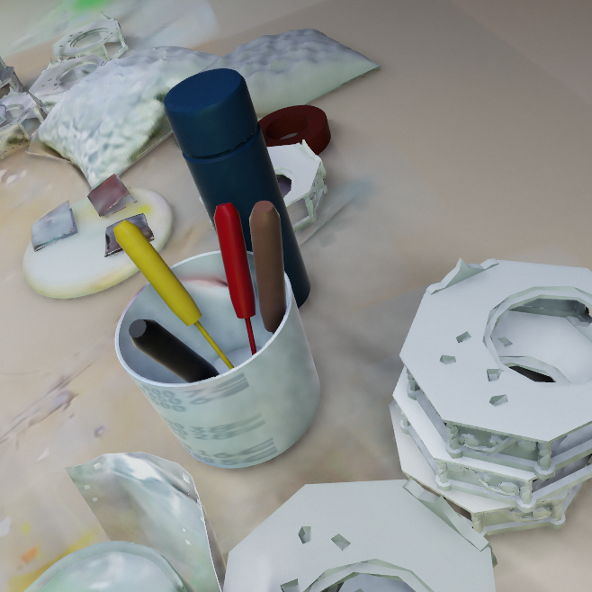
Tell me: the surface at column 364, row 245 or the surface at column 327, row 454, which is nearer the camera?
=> The surface at column 327, row 454.
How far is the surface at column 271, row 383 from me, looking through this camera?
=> Approximately 41.9 centimetres.
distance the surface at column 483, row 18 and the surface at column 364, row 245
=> Approximately 43.4 centimetres.
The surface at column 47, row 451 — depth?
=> Approximately 52.4 centimetres.
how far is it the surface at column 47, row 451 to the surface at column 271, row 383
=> Approximately 22.3 centimetres.
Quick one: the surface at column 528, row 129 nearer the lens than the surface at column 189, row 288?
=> No.
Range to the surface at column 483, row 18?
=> Approximately 86.1 centimetres.
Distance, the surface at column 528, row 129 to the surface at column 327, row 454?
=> Approximately 40.3 centimetres.
